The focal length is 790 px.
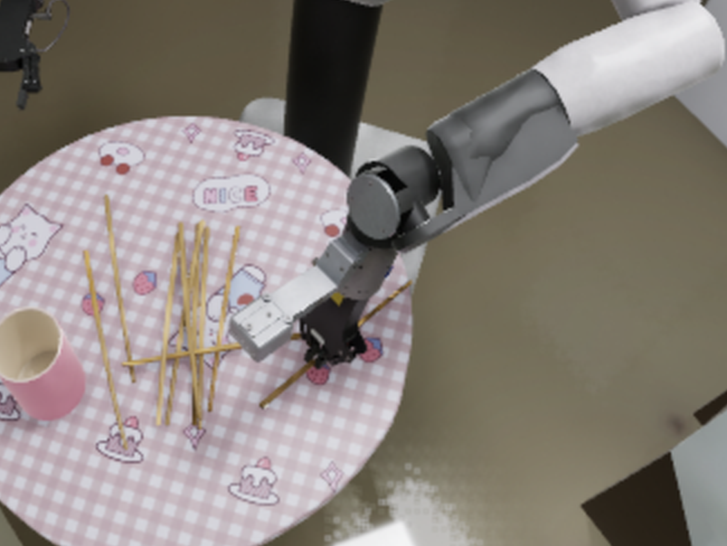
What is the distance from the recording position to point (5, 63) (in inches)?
34.51

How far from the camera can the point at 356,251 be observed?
2.319 ft

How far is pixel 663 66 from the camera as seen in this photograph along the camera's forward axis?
680mm

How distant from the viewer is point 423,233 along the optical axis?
67.3cm

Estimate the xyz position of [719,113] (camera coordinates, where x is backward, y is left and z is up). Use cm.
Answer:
(-217.4, -104.3, 50.4)

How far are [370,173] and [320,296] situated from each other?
0.12m

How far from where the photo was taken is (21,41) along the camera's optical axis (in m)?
0.88

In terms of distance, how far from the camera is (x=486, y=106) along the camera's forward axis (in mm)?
682

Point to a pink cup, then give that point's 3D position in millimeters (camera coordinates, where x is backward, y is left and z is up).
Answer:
(43, 352), at (-870, 374, -82)

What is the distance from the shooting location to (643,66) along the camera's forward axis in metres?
0.67

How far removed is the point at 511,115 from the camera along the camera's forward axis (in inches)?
26.69

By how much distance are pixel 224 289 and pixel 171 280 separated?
0.07 metres

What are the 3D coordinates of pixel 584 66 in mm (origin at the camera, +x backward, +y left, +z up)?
(-674, -192, 189)
